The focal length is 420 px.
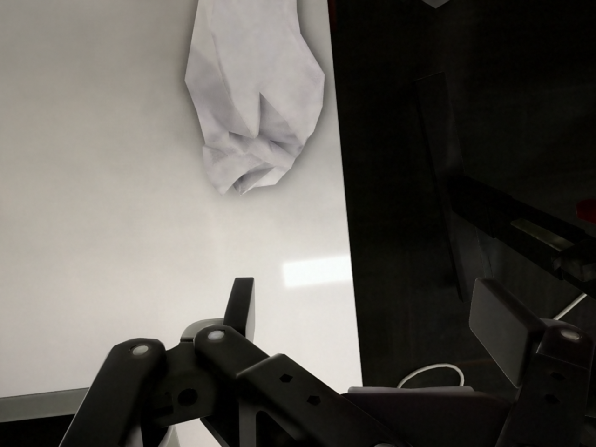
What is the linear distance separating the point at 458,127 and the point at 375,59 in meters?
0.279

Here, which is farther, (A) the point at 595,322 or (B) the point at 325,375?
(A) the point at 595,322

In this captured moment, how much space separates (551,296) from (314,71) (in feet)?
4.283

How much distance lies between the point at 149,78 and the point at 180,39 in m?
0.026

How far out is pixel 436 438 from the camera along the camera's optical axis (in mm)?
83

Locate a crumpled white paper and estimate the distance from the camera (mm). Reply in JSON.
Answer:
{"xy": [246, 143], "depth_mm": 203}

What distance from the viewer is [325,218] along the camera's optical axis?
0.246 m

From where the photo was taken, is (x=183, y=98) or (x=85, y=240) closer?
(x=183, y=98)

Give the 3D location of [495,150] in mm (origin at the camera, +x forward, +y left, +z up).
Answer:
(1105, -523, 193)

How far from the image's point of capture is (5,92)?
0.221 m

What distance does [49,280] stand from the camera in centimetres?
25.3

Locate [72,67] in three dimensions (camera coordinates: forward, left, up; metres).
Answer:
(0.218, 0.118, 0.082)

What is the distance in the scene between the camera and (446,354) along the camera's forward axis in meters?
1.285

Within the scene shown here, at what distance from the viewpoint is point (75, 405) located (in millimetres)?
278

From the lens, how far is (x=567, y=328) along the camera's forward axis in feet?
0.389

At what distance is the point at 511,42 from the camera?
1029 mm

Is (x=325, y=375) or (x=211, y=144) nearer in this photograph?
(x=211, y=144)

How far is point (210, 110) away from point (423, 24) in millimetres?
979
